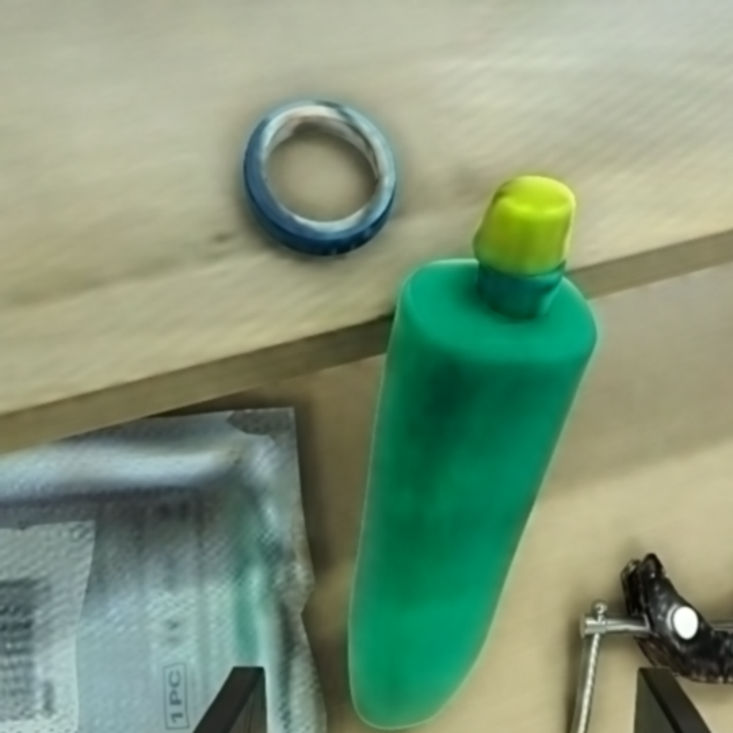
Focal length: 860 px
the spot at pixel (142, 333) lateral displacement relative to the gripper ... Left: 3 inches.
the small blue tape roll seen at (282, 123) left or right of hand ... Left.
fingertips → the green squeeze bottle seen at (443, 500) ... 2 inches.
the small blue tape roll seen at (282, 123) depth (from camera) ... 8 inches.
